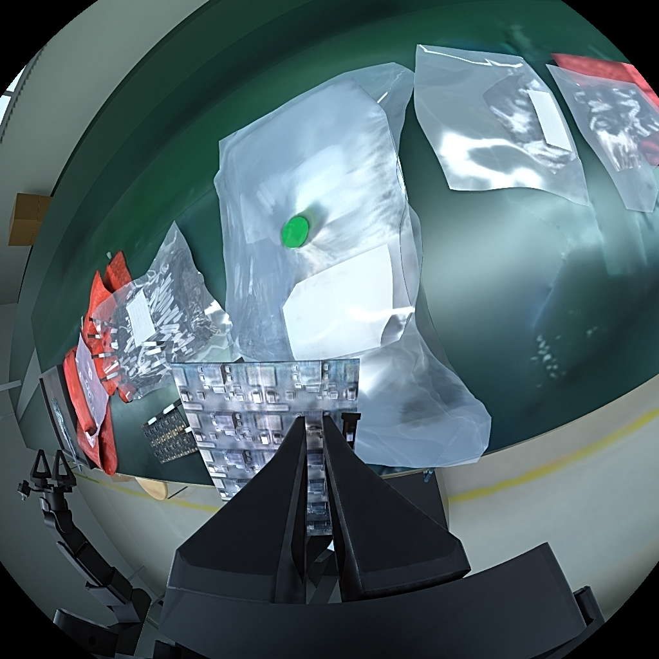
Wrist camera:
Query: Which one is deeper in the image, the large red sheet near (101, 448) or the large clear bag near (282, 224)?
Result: the large red sheet
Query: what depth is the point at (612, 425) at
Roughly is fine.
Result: approximately 69 cm
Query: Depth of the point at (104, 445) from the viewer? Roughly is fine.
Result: approximately 46 cm
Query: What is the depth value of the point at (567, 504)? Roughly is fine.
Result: approximately 78 cm
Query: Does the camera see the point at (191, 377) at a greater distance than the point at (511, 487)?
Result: no
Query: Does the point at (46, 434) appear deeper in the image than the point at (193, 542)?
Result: yes
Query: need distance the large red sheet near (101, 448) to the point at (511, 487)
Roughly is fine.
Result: approximately 145 cm
